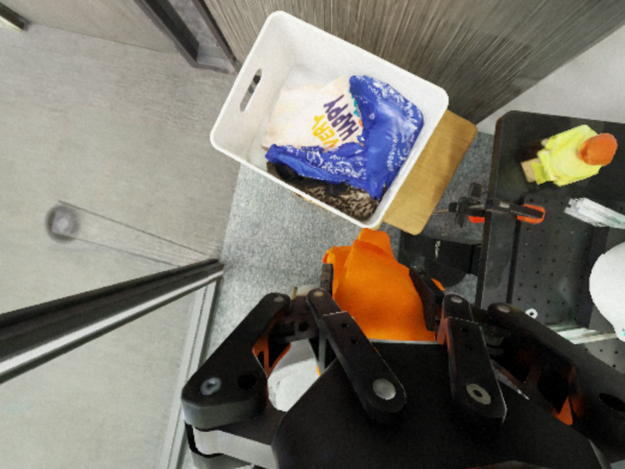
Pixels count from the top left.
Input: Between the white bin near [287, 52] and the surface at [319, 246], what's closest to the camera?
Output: white bin near [287, 52]
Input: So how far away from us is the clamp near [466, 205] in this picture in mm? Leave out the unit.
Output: 487
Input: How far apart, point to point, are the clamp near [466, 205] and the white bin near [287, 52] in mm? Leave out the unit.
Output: 520
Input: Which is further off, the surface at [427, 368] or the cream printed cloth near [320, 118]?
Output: cream printed cloth near [320, 118]
